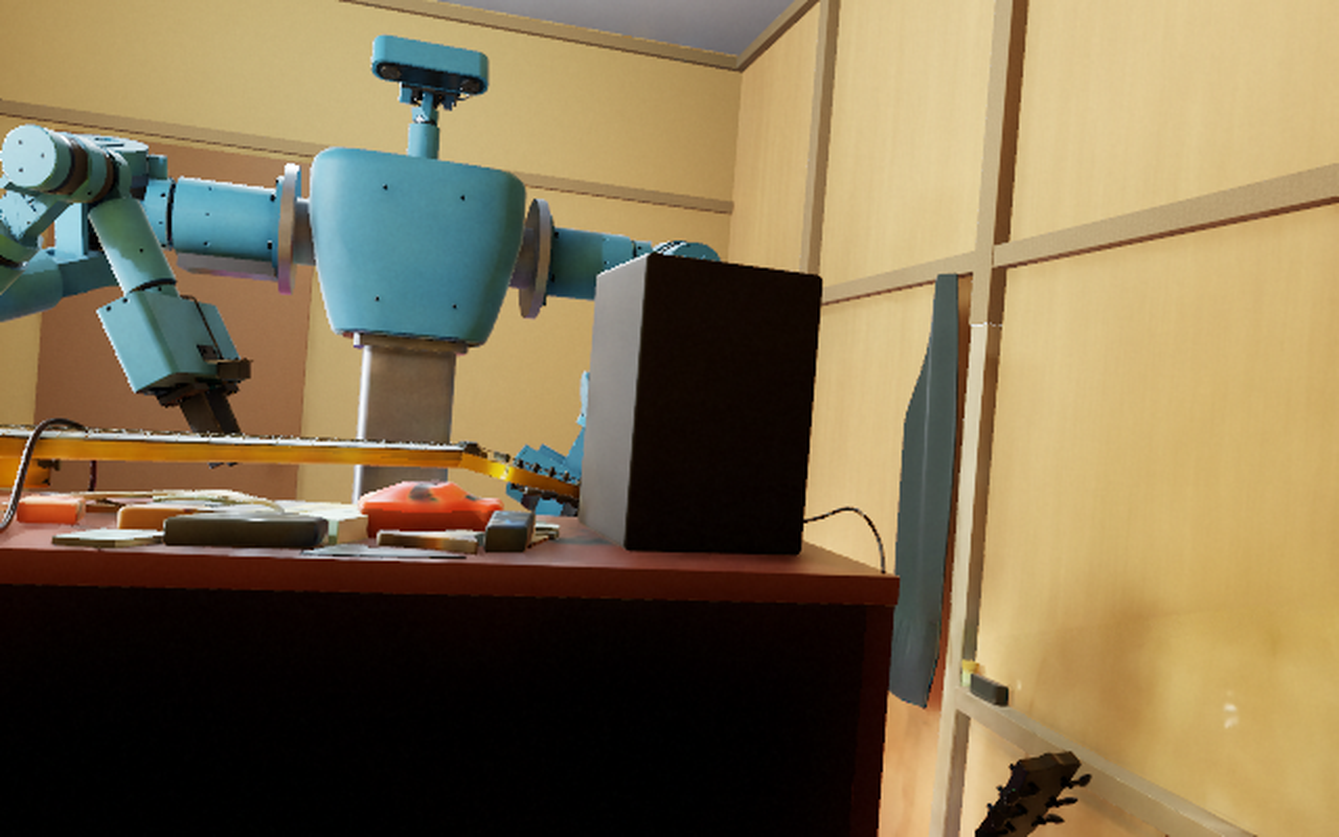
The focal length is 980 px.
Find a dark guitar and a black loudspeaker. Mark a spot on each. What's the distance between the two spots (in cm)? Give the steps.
Dark guitar: at (1038, 783), depth ≈ 96.5 cm
Black loudspeaker: at (670, 356), depth ≈ 80.0 cm
Difference in the image plane ≈ 54.9 cm
Depth difference = 96.5 − 80.0 = 16.5 cm
Distance = √(difference in the image plane² + depth difference²) = √(54.9² + 16.5²) = 57.3 cm
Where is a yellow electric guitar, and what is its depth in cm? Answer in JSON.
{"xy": [314, 453], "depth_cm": 85.2}
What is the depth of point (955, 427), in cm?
208.0
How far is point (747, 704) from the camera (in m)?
0.75
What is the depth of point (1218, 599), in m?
1.47
